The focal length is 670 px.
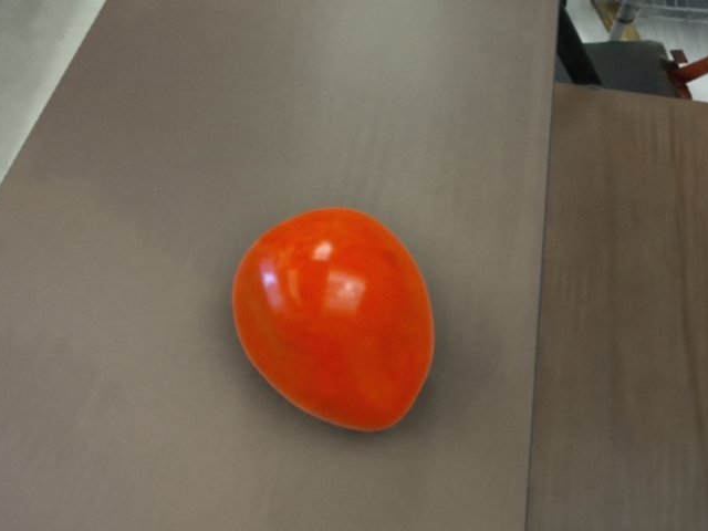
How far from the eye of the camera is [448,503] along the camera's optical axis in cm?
14.3

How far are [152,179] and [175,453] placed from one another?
3.11 inches

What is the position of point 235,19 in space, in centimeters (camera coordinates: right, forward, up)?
(-3.9, 22.4, 8.2)

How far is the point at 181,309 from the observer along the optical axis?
0.555ft

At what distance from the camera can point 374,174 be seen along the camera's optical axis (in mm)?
189

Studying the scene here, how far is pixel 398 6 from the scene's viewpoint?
8.82 inches

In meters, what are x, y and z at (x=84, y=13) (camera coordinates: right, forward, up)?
(-0.584, 1.467, 0.546)

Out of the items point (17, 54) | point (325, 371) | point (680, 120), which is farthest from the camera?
point (17, 54)

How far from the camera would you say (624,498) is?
0.884ft

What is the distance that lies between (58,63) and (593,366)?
1385 millimetres

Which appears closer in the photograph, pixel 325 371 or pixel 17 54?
pixel 325 371

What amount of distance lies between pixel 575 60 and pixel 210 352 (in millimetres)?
293

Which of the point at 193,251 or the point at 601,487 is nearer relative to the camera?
the point at 193,251

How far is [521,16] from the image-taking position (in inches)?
8.64

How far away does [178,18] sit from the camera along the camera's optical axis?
225 mm

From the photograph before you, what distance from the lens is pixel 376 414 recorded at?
0.136 metres

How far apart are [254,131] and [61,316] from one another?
7.4cm
